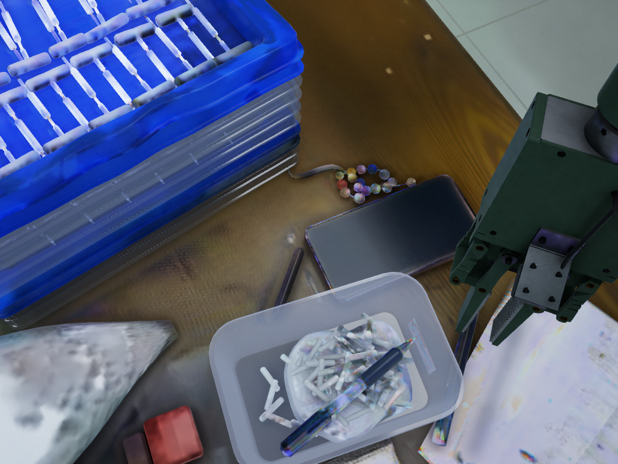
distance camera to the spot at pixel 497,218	0.37 m
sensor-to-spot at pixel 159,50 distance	0.48 m
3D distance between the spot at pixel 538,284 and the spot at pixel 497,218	0.05 m
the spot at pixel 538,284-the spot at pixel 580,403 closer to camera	the spot at pixel 538,284
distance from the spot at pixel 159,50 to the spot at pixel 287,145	0.16 m
